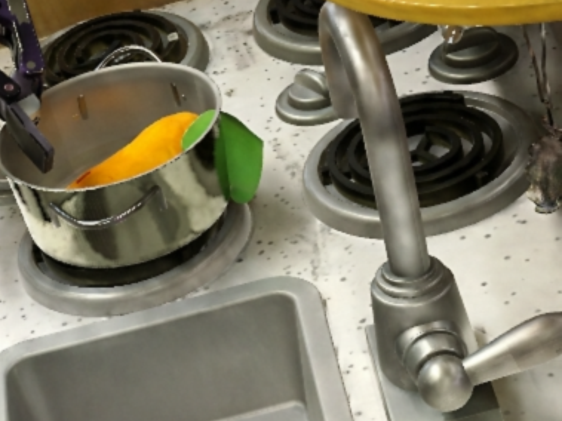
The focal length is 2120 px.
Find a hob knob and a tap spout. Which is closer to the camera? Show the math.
Hob knob: pixel (473, 42), depth: about 126.3 cm
Tap spout: pixel (368, 92), depth: about 93.7 cm
Depths: 93.7 < 126.3
Closer to the camera: tap spout
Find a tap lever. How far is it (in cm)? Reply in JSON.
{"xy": [441, 362], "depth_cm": 95.7}
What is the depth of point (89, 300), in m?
1.15
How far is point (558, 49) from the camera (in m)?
1.26
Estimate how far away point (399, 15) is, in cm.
85.0
